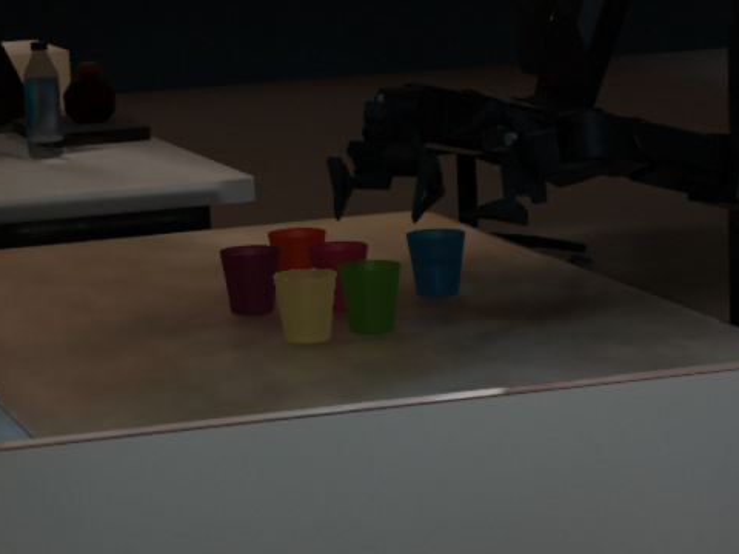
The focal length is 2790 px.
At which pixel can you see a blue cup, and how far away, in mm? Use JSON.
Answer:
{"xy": [447, 250], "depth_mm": 3677}

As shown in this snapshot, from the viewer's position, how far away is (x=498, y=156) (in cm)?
377.2

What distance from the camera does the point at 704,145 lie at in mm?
3401

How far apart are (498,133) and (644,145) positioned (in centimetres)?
18.4

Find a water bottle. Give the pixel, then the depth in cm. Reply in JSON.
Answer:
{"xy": [45, 145], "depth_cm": 506.4}

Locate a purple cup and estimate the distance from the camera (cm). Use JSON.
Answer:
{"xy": [253, 271], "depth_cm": 360.5}

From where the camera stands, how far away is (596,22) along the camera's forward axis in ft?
12.532

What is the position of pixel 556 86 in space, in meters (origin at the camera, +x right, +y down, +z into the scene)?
(0.262, -0.266, 3.899)

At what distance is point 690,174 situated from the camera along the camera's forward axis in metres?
3.394

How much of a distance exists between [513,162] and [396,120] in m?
0.283

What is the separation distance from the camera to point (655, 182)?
341.5 cm

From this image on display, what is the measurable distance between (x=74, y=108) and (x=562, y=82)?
169.5 cm

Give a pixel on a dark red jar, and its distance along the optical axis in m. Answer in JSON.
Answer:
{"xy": [99, 99], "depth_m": 5.353}

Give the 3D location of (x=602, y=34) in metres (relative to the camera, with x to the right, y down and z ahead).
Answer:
(0.321, -0.334, 3.834)

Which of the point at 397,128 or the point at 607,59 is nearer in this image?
the point at 397,128

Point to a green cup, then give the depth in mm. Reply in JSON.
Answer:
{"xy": [376, 285], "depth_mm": 3449}

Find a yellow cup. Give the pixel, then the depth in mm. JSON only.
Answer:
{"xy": [307, 322], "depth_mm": 3416}

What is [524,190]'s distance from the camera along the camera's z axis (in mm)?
3342

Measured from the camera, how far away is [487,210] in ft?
11.051

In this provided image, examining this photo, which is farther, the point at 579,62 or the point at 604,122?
the point at 579,62

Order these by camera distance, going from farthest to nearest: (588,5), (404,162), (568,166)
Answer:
(588,5), (404,162), (568,166)

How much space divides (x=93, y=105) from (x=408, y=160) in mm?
1896

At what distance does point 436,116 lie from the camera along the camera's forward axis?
146.23 inches
